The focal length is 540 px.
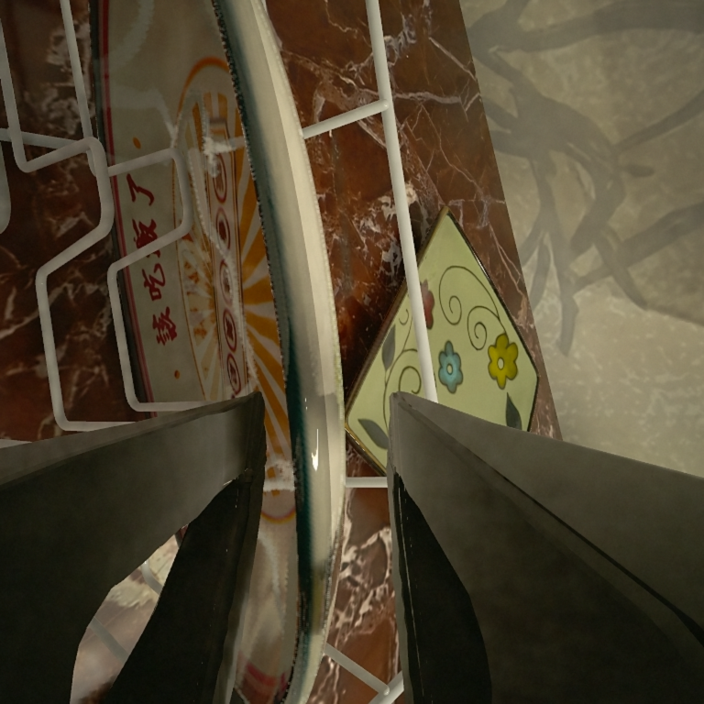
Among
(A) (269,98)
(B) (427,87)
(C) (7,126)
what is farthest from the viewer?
(B) (427,87)

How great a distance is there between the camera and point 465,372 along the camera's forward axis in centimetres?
43.3

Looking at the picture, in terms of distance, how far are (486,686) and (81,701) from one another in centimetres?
21.4

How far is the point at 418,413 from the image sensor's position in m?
0.058

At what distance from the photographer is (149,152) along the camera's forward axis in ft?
0.629

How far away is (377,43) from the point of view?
0.199 m

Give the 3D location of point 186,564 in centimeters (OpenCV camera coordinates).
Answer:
(-2.2, 2.8, 7.2)

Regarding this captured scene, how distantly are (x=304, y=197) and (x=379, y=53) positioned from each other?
6.48 inches

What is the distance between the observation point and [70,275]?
0.221 m

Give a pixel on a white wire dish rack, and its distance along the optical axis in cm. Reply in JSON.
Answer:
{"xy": [88, 144], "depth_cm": 14.7}

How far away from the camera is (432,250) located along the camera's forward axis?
0.397 m

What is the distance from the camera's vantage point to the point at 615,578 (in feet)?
0.062

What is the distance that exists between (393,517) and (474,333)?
385 mm

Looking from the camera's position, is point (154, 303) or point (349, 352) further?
point (349, 352)

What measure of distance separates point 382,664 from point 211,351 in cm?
26.4

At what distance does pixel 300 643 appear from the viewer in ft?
0.247

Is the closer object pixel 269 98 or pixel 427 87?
pixel 269 98

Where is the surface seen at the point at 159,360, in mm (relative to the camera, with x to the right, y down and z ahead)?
(-81, 4, 228)
